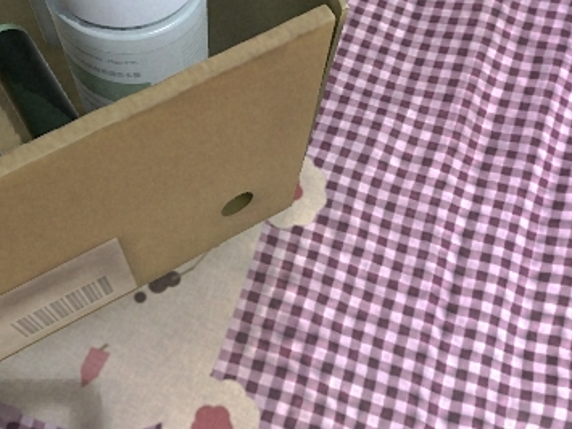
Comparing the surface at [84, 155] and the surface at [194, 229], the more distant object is the surface at [194, 229].
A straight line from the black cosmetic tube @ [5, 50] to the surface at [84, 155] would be 13.4cm long.
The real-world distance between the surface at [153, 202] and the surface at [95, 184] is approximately 2.8cm.
